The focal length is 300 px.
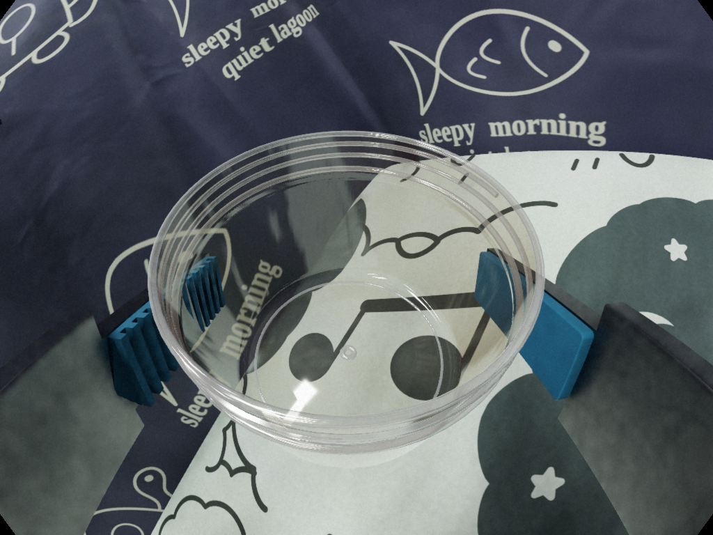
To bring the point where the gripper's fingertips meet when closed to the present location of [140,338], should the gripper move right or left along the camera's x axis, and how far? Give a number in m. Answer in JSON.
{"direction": "left", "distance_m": 0.038}

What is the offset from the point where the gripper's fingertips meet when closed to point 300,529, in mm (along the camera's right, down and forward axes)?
(-47, 226, 101)

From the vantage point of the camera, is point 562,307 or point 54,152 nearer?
point 562,307

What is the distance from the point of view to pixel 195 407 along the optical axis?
0.31 meters

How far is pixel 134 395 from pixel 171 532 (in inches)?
17.31

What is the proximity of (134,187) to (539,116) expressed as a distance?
0.46 m

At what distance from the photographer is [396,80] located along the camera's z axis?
1.144 feet

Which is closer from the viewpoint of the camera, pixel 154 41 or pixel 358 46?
pixel 154 41

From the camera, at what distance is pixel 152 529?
0.25 metres

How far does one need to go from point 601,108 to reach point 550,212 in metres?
0.14

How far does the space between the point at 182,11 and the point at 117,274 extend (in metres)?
0.34

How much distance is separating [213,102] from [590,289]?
1.492ft

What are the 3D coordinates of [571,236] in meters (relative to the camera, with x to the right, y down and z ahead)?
(0.199, -0.029, 0.227)

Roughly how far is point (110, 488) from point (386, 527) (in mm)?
369

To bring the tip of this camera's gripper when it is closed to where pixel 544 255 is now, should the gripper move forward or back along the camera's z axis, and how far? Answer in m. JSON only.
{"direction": "forward", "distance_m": 0.147}

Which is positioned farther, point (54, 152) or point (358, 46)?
point (358, 46)

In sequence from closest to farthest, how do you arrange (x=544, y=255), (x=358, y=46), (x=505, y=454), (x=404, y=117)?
(x=505, y=454) < (x=544, y=255) < (x=358, y=46) < (x=404, y=117)

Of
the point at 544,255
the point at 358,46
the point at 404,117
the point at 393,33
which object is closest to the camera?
the point at 544,255

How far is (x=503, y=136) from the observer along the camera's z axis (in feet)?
1.09

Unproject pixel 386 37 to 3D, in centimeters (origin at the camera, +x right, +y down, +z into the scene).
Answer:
(3.8, -28.6, 29.4)

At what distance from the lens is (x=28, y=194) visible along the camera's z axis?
146 mm

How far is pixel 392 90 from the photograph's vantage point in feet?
1.22

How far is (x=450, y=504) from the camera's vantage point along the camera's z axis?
15.4 centimetres

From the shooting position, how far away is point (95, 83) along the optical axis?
0.19m

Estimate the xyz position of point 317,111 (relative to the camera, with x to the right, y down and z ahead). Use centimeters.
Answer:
(-6.0, -23.9, 41.2)

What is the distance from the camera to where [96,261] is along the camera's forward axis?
20.5 centimetres

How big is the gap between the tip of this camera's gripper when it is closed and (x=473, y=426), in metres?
0.17
